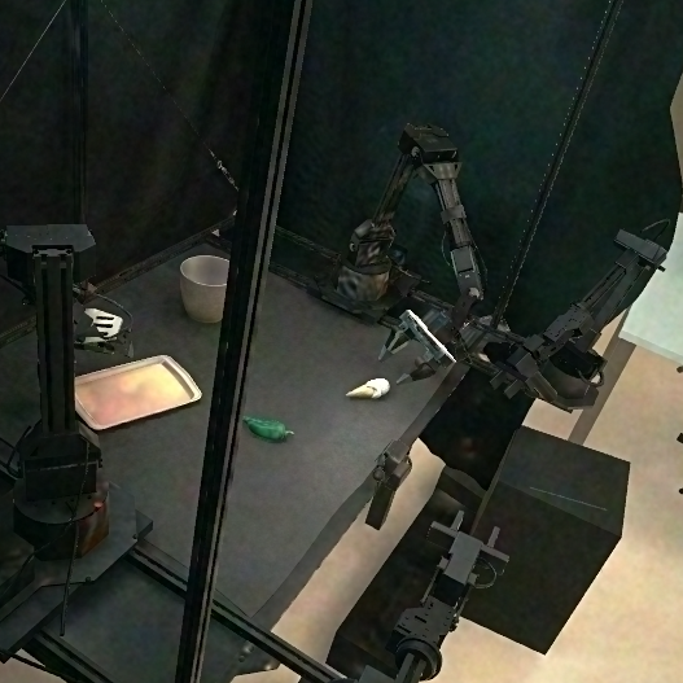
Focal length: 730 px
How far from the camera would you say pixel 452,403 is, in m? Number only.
2.02

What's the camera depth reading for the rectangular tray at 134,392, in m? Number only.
1.36

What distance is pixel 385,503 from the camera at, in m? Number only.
2.14

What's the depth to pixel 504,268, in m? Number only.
1.76

